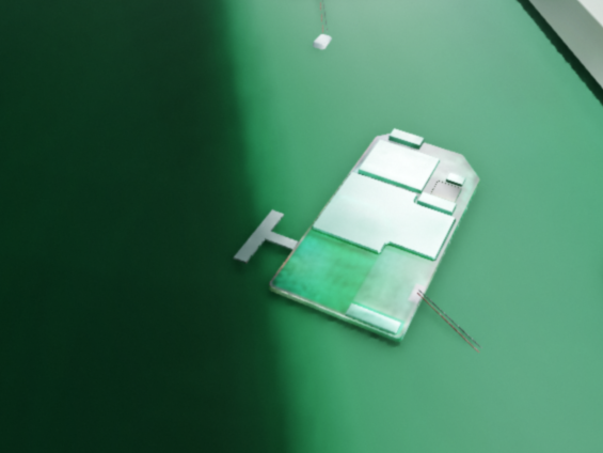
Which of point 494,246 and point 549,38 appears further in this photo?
point 549,38

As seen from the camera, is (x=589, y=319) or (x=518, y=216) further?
(x=518, y=216)

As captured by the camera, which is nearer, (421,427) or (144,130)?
(421,427)

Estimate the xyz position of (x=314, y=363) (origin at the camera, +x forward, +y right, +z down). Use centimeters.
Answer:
(19.7, 0.4, 3.9)

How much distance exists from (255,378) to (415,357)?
0.046 m

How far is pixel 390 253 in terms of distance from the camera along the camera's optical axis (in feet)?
0.725

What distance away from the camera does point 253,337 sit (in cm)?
20.4

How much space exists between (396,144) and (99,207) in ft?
0.356

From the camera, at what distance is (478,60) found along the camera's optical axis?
0.308m

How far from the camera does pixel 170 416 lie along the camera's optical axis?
187 mm

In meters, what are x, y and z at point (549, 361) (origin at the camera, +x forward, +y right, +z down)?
(0.195, 0.072, 0.039)

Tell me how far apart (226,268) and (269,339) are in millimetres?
31

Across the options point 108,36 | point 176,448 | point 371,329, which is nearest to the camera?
point 176,448

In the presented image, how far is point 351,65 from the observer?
305 millimetres

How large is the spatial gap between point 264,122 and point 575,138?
0.127m

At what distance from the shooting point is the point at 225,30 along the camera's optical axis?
326mm

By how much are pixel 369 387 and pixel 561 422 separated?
53mm

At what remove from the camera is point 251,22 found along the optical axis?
13.03 inches

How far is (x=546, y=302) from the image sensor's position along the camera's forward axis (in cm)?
21.0

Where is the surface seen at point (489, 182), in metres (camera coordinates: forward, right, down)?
(0.249, 0.070, -0.016)

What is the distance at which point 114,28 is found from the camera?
326 mm

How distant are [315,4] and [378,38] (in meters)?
0.044

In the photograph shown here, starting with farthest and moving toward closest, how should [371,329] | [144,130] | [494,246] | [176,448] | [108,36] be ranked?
[108,36] → [144,130] → [494,246] → [371,329] → [176,448]
